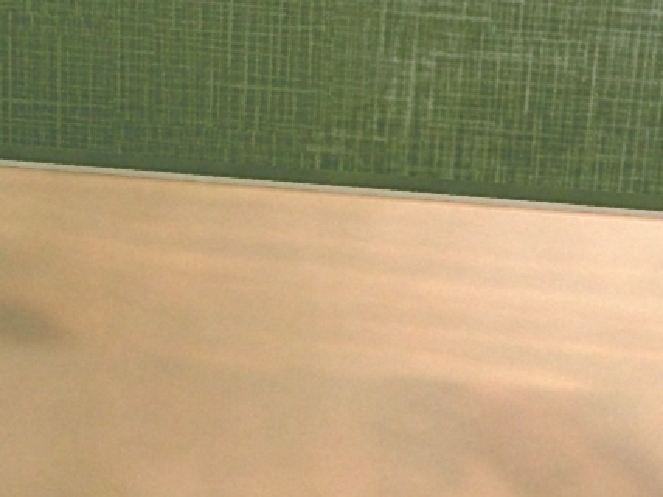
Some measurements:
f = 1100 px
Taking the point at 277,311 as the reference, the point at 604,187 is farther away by 0.728m.
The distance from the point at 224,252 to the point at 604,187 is 0.779m.
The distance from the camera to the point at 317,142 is 0.992m.
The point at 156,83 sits 0.997m from the camera.
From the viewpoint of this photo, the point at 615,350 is 0.239m away.
